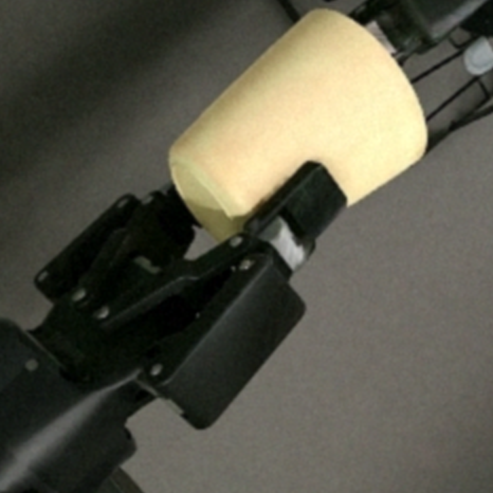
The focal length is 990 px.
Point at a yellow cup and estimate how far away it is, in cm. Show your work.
Location: (369, 100)
Endpoints: (186, 204), (397, 63)
Apparent size = sqrt((397 - 186)^2 + (204 - 63)^2) = 254 px
Actual size ≈ 9.9 cm
Distance from the camera = focal length * actual size / apparent size = 990 * 9.9 / 254 = 38.6 cm
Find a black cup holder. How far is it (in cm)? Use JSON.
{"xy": [479, 56], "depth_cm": 64.4}
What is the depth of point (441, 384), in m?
0.797
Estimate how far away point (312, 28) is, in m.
0.383
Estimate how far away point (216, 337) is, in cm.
33.0
